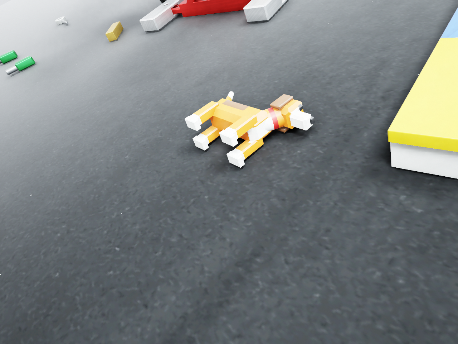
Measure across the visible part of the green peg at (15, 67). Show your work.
Physical size ≈ 2.8 cm
Endpoints: (6, 73), (33, 59)
Size in pixels = √((33 − 6)² + (73 − 59)²) = 30 px
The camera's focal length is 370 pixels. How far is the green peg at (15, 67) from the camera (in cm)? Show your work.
Depth = focal length × physical size ÷ size in pixels = 370 × 2.8 ÷ 30 = 34.5 cm
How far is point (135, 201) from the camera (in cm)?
15.3
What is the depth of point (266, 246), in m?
0.12
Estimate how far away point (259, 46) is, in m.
0.23
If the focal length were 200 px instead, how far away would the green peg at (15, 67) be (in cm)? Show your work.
Depth = focal length × physical size ÷ size in pixels = 200 × 2.8 ÷ 30 = 18.7 cm
